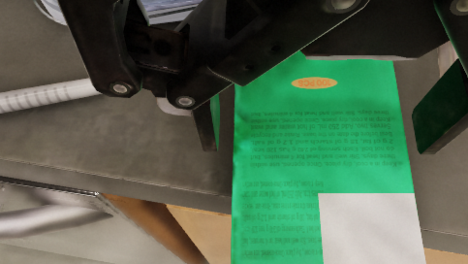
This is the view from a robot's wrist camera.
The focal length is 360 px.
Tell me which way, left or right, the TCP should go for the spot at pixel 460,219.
Right.
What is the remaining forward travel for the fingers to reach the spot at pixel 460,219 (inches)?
0.9 in.
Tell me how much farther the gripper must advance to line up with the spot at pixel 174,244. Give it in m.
0.310 m.
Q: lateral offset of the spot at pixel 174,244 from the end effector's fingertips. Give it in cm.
Left 12.0 cm.
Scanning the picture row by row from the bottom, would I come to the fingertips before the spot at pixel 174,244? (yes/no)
No.
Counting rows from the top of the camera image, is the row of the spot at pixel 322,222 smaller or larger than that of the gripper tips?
Larger.
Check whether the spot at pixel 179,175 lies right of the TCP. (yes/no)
No.
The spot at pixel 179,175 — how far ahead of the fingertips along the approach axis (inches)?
0.9 in.
